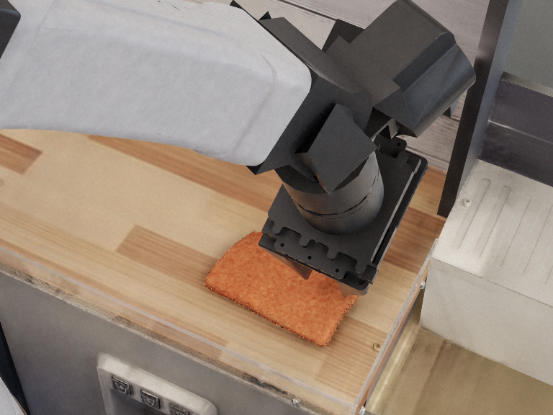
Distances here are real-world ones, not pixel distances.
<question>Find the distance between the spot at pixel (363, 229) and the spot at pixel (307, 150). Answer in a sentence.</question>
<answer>Between the spot at pixel (363, 229) and the spot at pixel (307, 150), the distance is 17.2 cm.</answer>
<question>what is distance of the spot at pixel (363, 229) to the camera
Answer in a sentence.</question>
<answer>From where the picture was taken, the spot at pixel (363, 229) is about 64.9 cm away.</answer>
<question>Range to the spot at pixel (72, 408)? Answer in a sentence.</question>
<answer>The distance from the camera to the spot at pixel (72, 408) is 100.3 cm.</answer>
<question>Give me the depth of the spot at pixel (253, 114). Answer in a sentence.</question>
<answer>The distance between the lens and the spot at pixel (253, 114) is 45.5 cm.</answer>
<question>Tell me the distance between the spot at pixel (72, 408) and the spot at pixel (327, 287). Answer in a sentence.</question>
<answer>In the real scene, the spot at pixel (72, 408) and the spot at pixel (327, 287) are separated by 36.5 cm, point to point.</answer>
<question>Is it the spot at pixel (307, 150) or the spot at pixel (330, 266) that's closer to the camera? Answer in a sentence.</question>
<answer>Between the spot at pixel (330, 266) and the spot at pixel (307, 150), the nearer to the camera turns out to be the spot at pixel (307, 150).</answer>
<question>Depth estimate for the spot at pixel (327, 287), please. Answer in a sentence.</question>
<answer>The distance from the camera to the spot at pixel (327, 287) is 76.5 cm.</answer>
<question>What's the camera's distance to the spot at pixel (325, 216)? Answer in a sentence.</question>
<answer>The image puts the spot at pixel (325, 216) at a depth of 60.3 cm.</answer>
